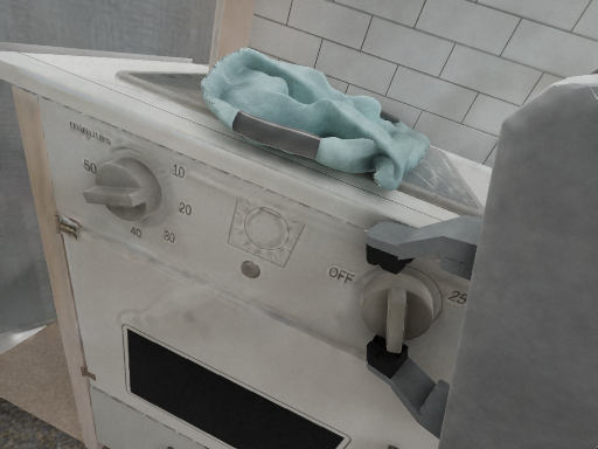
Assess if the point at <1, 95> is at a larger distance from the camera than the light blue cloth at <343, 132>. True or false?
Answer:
True.
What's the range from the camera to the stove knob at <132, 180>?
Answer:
Depth: 159 mm.
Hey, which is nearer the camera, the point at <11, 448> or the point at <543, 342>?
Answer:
The closer one is the point at <543, 342>.
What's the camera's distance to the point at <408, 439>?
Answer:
Close to 201 mm.
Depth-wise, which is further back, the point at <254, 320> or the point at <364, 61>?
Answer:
The point at <364, 61> is further.
